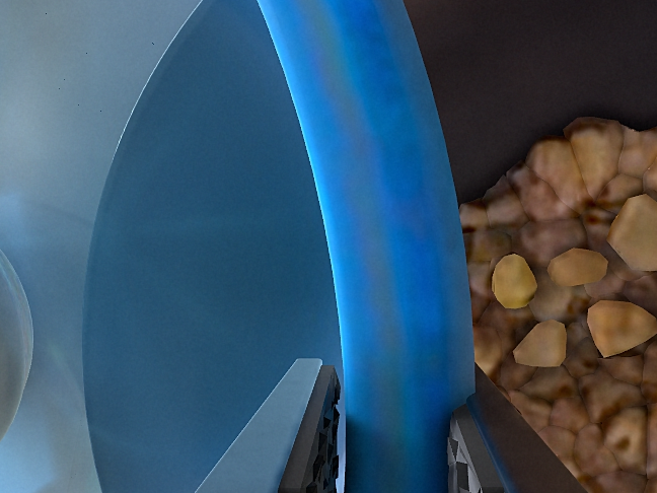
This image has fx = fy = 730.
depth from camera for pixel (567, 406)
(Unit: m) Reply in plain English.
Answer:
Pixel (567, 406) is at a depth of 0.437 metres.
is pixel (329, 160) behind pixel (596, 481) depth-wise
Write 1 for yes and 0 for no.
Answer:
0
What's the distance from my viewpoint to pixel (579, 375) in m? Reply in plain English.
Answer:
The distance between the camera and pixel (579, 375) comes out to 0.432 metres.
